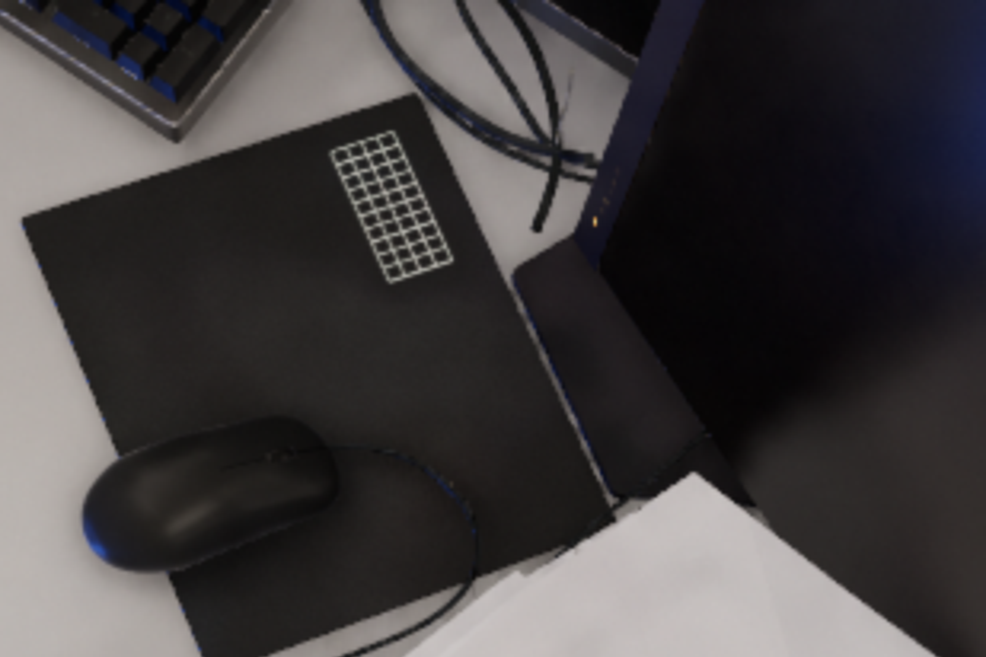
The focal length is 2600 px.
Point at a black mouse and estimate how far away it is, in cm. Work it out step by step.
Pixel: (151, 505)
Edges: (86, 538), (325, 443)
Apparent span = sqrt((325 - 86)^2 + (538 - 443)^2) = 257 px
Physical span ≈ 11.8 cm
Distance = focal length * physical span / apparent span = 2600 * 11.8 / 257 = 119.4 cm
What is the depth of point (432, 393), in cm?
124.2
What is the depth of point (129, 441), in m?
1.212
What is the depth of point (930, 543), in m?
1.086
